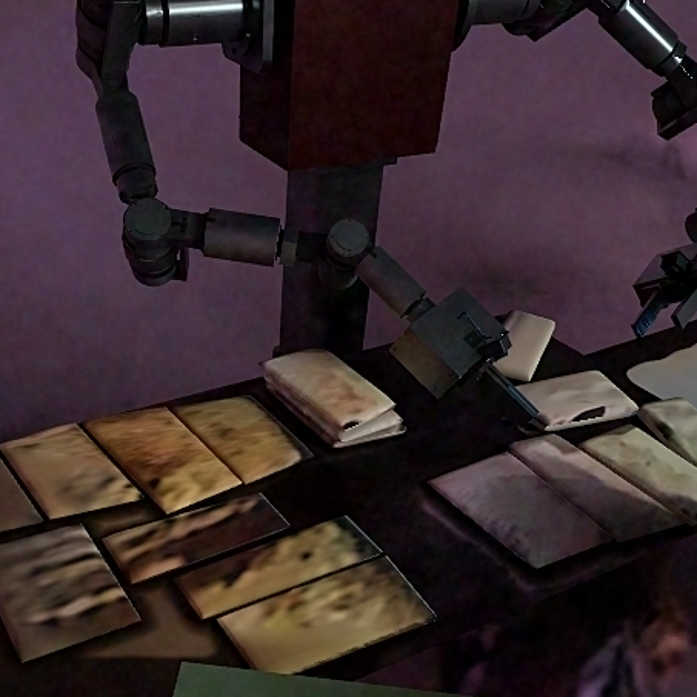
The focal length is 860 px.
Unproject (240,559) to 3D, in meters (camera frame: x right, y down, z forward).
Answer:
(-0.103, 0.203, 0.797)

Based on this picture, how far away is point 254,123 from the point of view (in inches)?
55.50

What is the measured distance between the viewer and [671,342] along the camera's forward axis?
166.2 cm

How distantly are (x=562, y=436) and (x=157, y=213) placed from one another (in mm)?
569

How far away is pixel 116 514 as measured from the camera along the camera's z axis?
33.76 inches

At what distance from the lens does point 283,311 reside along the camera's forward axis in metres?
1.59

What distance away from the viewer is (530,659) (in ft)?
2.21

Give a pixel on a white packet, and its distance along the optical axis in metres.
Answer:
[577,410], 1.087 metres

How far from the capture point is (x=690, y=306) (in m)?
1.24

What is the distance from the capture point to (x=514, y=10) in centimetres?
148.7

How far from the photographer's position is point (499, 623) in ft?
2.32

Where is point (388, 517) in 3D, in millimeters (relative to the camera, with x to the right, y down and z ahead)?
(41, 180, 896)
